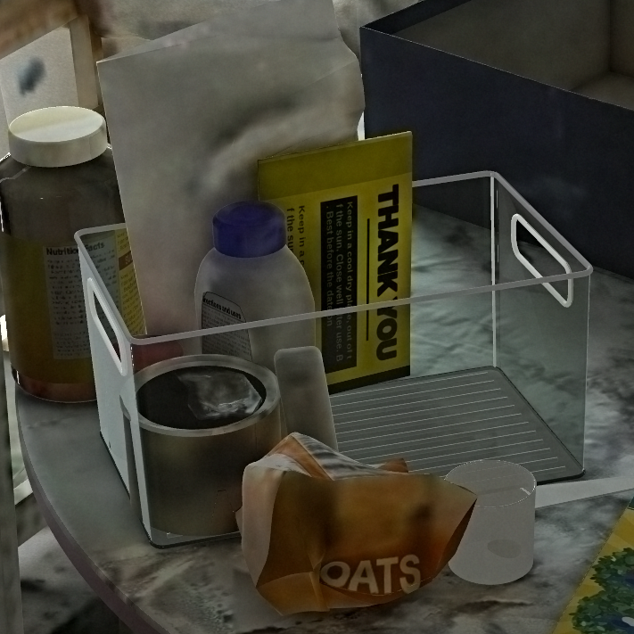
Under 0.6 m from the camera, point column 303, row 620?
No.

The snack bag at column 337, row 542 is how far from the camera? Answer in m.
Close to 1.19 m.

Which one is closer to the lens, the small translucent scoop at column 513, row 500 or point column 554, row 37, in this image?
The small translucent scoop at column 513, row 500 is closer to the camera.

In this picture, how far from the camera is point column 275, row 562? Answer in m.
The depth is 1.17 m.

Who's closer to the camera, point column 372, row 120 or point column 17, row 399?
Going with point column 17, row 399.

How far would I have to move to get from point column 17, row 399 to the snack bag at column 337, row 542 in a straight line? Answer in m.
I'd say 0.31 m.

